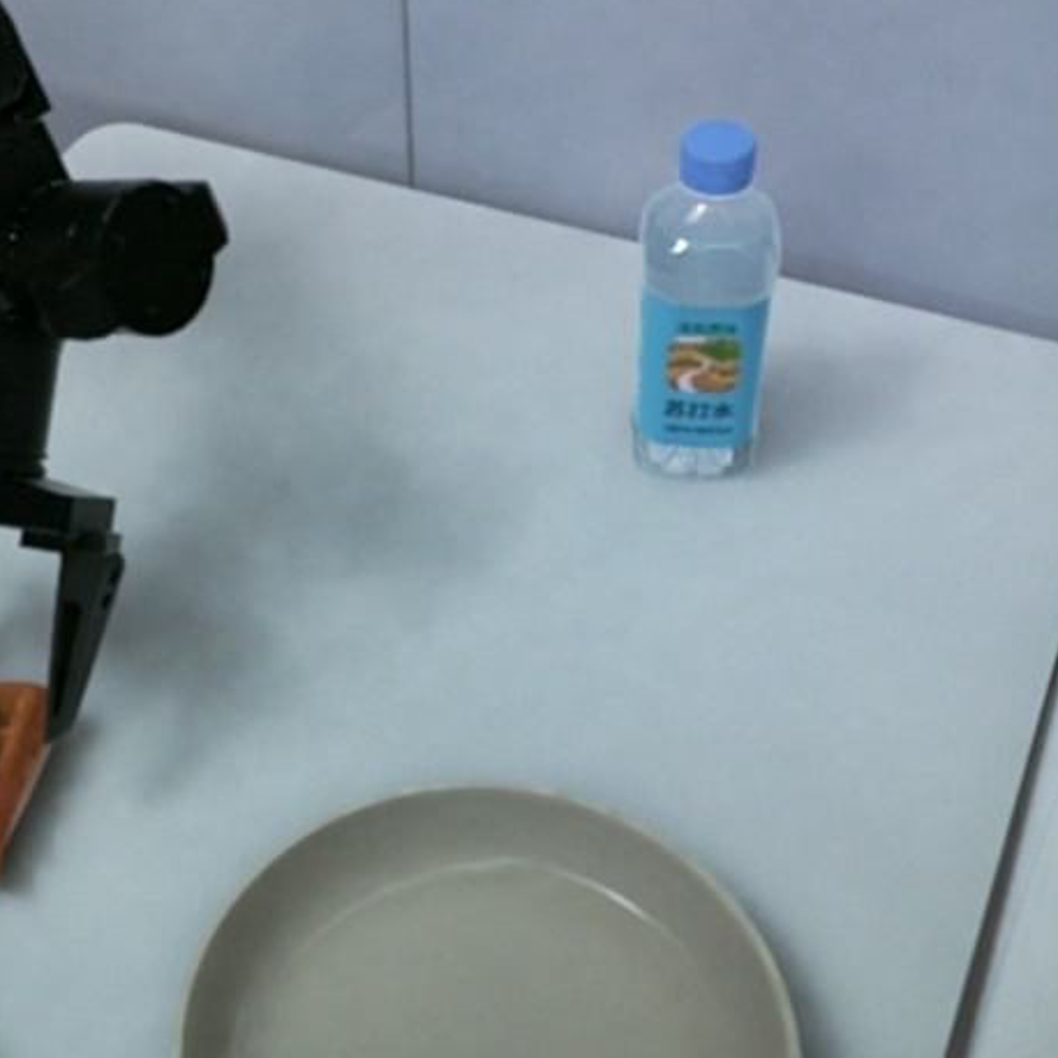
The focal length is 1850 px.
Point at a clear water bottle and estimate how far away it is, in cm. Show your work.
Position in the image: (728, 280)
Edges: (637, 322), (766, 328)
Span in the image = √((766 − 637)² + (328 − 322)²) = 129 px
Actual span ≈ 5.5 cm
Depth = focal length × actual span ÷ span in the image = 1850 × 5.5 ÷ 129 = 78.9 cm
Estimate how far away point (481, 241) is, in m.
1.004
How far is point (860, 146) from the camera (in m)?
0.900
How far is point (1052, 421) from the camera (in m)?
0.869
